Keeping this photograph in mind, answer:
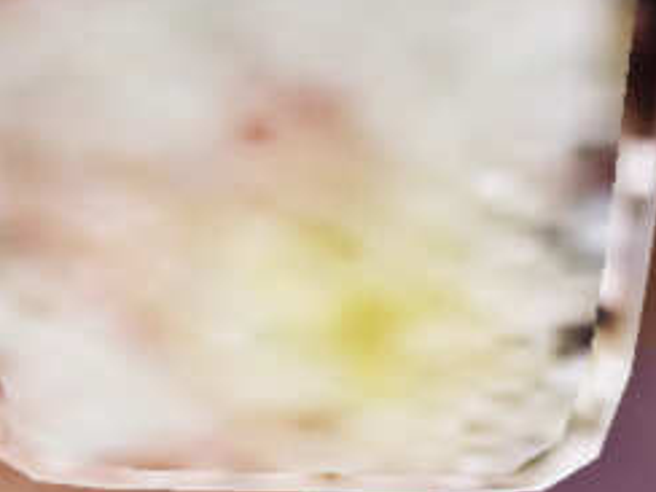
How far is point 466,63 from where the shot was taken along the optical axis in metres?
0.083

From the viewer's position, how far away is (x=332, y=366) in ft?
0.314

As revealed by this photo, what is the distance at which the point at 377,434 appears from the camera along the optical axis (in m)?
0.099

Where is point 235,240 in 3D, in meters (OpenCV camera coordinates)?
(-0.007, 0.000, 0.090)

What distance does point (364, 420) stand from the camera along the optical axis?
98 millimetres

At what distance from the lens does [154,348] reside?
95 mm

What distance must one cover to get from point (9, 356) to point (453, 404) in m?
0.034

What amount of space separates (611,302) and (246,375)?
27 mm

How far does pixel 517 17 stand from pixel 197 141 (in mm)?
22

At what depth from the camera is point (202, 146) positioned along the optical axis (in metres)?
0.086

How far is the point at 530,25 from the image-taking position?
82 millimetres

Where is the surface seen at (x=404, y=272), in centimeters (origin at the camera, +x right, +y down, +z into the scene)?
(0.5, 0.2, 9.1)

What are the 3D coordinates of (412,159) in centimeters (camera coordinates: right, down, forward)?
(0.6, -0.6, 8.6)

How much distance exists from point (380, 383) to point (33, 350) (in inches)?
1.03

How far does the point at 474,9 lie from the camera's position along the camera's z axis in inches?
3.19

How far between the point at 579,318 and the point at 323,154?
23 millimetres

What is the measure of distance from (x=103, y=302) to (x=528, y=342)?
31 millimetres

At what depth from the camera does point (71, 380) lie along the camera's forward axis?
97mm
